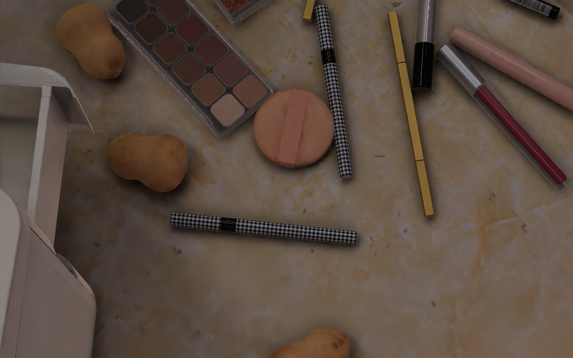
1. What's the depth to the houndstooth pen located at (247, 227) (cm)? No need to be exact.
Roughly 85 cm.
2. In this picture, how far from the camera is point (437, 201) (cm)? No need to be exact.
Roughly 86 cm.
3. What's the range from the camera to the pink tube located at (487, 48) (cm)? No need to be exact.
Roughly 88 cm.
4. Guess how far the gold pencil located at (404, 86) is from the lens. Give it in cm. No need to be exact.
Roughly 88 cm.
